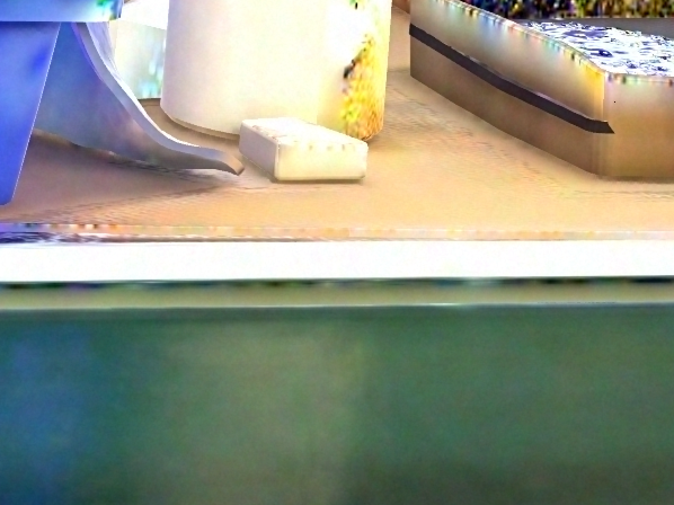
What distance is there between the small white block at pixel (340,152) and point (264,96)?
around 0.05 m

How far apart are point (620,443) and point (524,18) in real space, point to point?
around 0.44 m

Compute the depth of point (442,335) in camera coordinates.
around 1.65 m

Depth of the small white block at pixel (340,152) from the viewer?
around 1.78 m

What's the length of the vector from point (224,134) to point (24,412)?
around 0.31 m

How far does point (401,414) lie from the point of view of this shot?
around 1.56 m

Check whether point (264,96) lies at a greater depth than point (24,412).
yes

